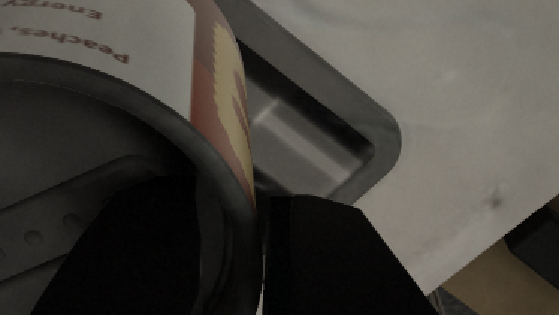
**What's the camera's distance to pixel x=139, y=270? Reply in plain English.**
Somewhere near 0.092 m.

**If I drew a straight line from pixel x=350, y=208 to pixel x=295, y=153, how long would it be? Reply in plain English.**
Around 0.122 m, point to point.

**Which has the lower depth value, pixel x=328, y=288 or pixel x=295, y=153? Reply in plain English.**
Going with pixel x=328, y=288.

